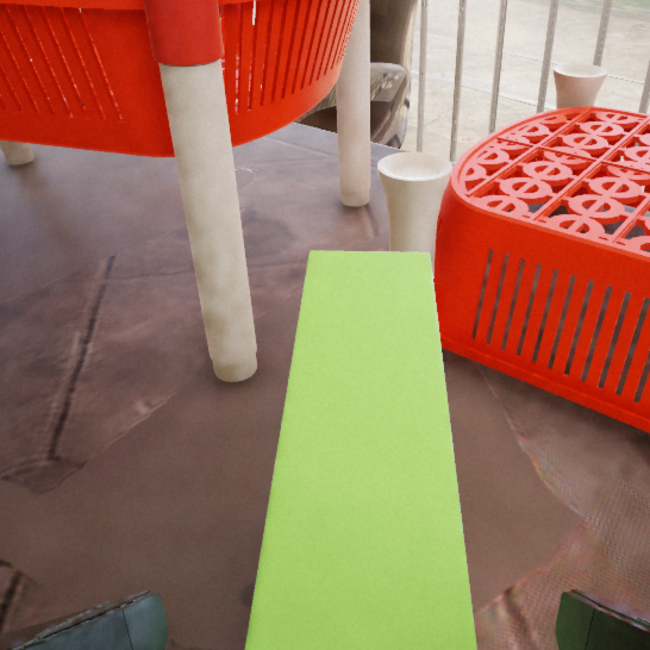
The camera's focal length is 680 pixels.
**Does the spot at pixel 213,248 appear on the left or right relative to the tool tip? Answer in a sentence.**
To bring the tool in line with the spot at pixel 213,248, nudge it left.

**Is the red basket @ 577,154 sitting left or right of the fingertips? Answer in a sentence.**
With the gripper as reference, the red basket @ 577,154 sits to the right.

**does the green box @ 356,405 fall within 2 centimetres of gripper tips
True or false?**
false

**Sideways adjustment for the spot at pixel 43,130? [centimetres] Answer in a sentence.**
Lining my fingers up with the spot at pixel 43,130 takes a sideways move of 13.2 centimetres to the left.

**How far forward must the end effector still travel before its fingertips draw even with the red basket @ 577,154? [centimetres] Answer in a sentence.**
The approach-axis offset between the TCP and the red basket @ 577,154 is 25.1 centimetres.

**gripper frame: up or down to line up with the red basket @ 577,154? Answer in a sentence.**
In the gripper's frame, the vertical direction toward the red basket @ 577,154 is up.

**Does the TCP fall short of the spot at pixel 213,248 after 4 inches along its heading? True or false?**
true

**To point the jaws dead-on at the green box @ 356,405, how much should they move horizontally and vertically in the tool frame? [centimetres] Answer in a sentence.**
To center the green box @ 356,405 on the tool axis, the gripper moves 0.2 centimetres to the left and 1.2 centimetres up.

